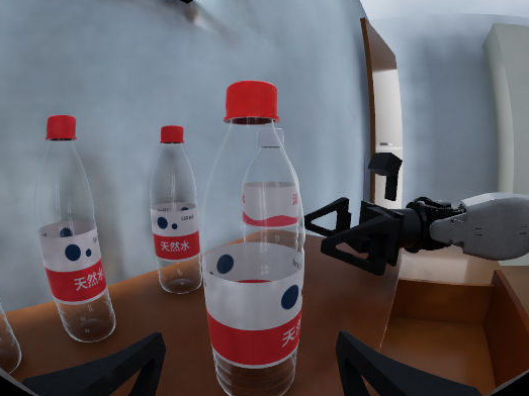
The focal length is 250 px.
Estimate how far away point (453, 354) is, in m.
0.245
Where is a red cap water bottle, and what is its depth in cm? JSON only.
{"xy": [62, 162], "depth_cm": 16.3}
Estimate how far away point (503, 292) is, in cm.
23.7
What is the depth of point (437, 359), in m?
0.249
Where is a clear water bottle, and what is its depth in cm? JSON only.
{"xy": [241, 312], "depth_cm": 11.8}
